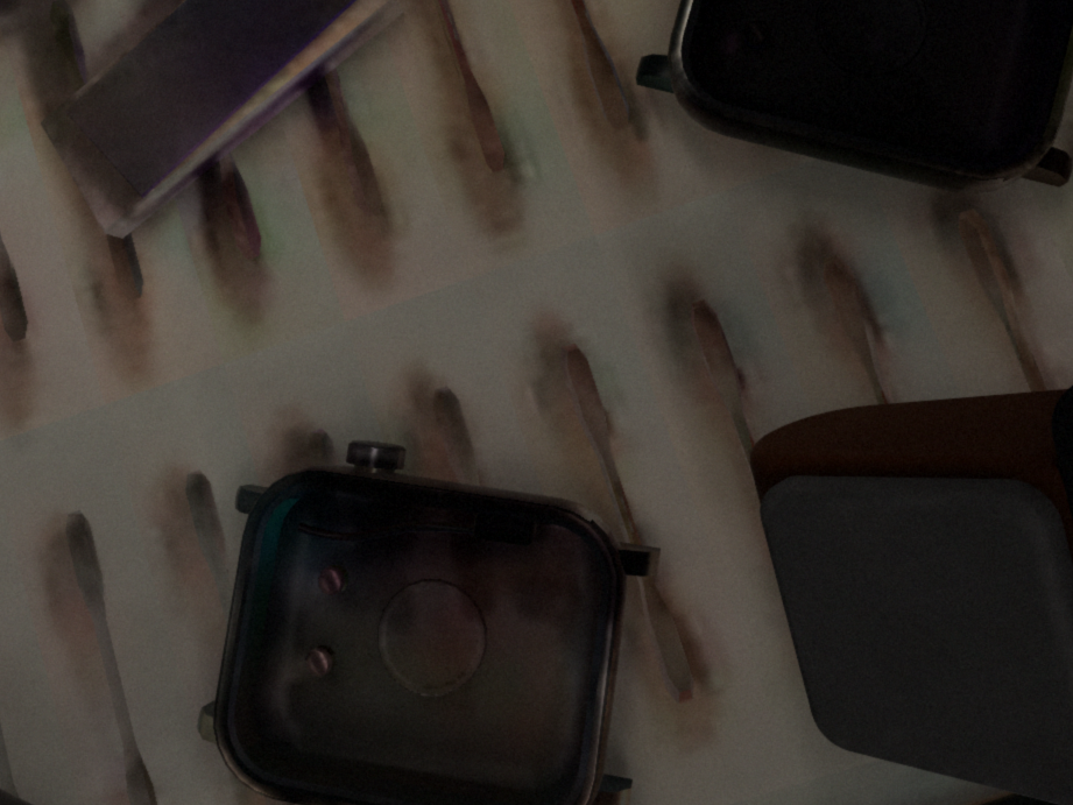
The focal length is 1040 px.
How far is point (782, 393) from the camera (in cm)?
12.3
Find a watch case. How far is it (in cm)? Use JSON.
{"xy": [399, 665], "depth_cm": 12.3}
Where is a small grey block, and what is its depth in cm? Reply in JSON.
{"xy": [100, 138], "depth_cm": 13.3}
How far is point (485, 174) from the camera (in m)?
0.13
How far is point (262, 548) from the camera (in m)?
0.12
